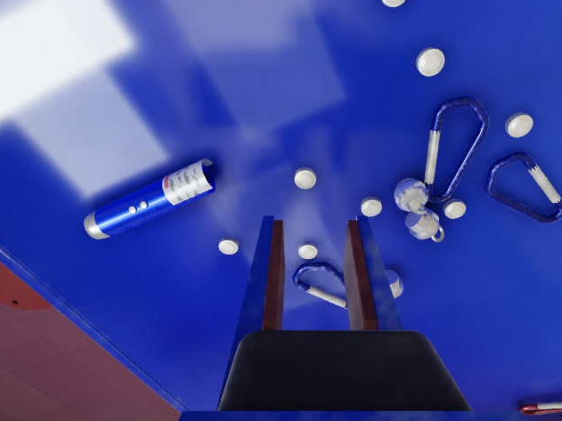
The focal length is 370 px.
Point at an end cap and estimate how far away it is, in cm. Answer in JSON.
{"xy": [405, 196], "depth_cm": 14.8}
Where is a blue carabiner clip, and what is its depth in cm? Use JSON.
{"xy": [493, 194], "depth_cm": 15.5}
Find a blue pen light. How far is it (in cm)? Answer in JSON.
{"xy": [105, 225], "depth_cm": 15.3}
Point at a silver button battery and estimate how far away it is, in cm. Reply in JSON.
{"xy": [517, 129], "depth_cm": 13.8}
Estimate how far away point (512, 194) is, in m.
0.159
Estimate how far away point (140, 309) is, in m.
0.202
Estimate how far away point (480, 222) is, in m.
0.168
